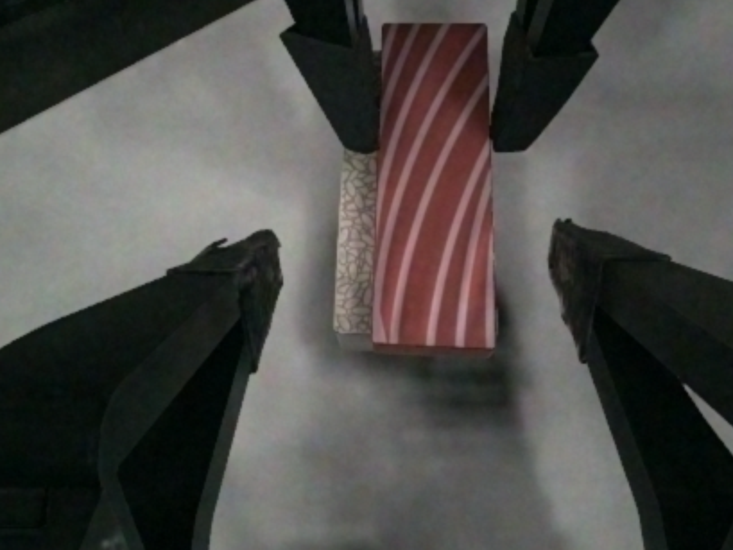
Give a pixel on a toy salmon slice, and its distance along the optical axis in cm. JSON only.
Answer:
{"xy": [441, 217], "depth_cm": 14.1}

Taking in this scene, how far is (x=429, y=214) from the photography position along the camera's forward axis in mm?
141

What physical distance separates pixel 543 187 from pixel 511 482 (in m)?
0.076

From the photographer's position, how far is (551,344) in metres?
0.168

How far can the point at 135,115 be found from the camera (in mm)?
193

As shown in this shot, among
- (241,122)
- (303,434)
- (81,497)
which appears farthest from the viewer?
(241,122)

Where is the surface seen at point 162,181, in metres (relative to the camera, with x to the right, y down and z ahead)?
(-0.055, -0.025, 0.186)

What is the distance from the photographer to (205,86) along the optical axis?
19.4 centimetres

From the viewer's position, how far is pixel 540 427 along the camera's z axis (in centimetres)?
16.2

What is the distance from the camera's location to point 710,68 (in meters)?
0.187

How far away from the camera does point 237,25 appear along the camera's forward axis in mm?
199

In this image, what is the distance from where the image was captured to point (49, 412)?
0.247 ft

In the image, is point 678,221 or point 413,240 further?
point 678,221

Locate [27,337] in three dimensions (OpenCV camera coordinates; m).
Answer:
(-0.044, 0.008, 0.091)

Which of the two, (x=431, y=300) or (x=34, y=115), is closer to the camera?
(x=431, y=300)

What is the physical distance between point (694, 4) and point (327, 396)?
0.153 meters

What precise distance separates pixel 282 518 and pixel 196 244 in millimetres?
72

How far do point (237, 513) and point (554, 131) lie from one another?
12.7 cm
